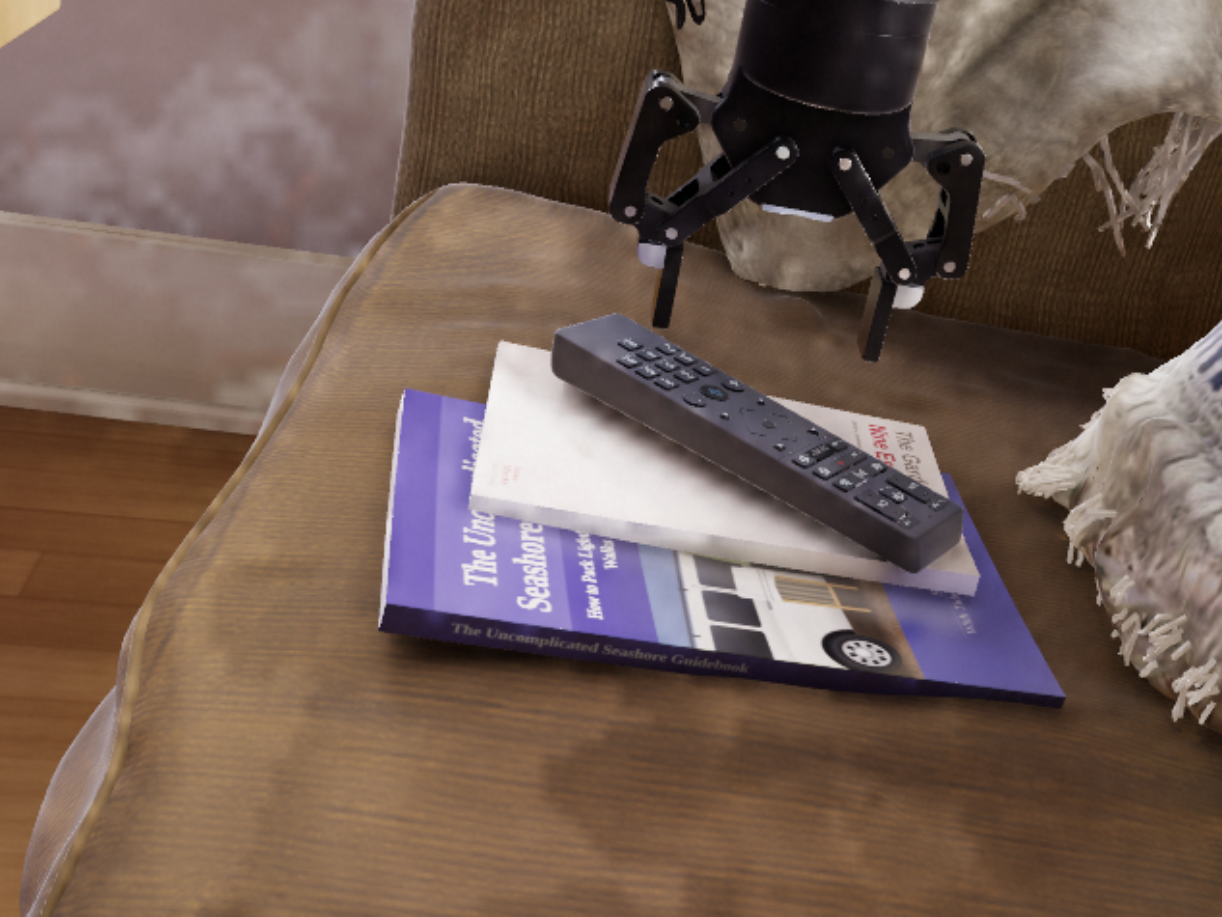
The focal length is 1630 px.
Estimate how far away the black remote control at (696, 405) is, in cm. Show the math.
Physical size ~ 17.8 cm
Endpoints: (558, 328), (952, 548)
Apparent size = sqrt((952 - 558)**2 + (548 - 328)**2) = 451 px
Distance = focal length * physical size / apparent size = 1630 * 17.8 / 451 = 64.3 cm
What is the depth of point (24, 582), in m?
1.233
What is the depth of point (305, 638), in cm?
51.6
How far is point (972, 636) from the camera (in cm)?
58.0
